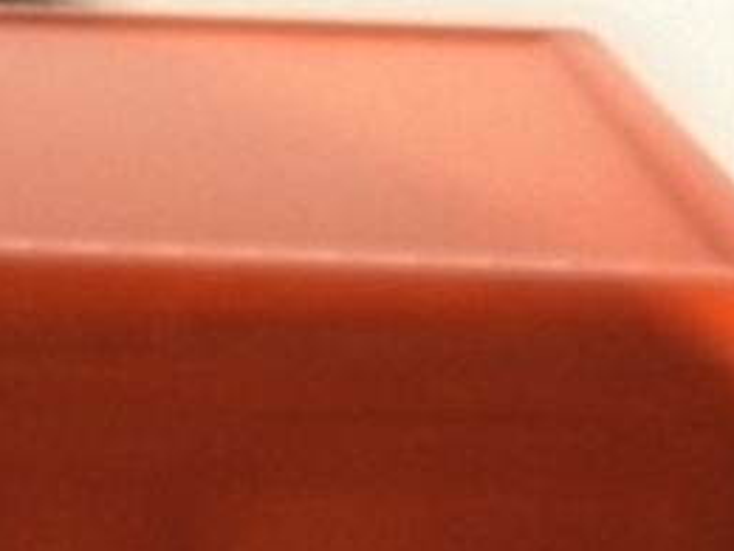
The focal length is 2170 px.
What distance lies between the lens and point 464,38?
0.120 m

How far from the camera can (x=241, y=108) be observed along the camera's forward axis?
0.101 m

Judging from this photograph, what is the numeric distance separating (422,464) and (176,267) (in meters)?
0.011

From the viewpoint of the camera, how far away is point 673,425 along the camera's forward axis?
7.6cm

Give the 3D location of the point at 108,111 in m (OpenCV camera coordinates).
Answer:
(-0.012, -0.007, 0.099)

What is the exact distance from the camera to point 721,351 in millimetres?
75

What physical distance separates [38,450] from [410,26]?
5.2 centimetres

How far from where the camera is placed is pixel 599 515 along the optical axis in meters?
0.077

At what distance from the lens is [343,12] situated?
4.87 inches

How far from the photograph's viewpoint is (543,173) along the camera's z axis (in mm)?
92

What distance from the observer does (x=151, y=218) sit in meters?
0.082

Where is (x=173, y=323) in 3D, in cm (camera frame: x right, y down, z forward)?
(-0.7, 0.2, 7.3)

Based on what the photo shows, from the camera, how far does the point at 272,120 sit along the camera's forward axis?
0.325ft

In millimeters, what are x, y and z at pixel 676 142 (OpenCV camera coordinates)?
(13, -6, 96)
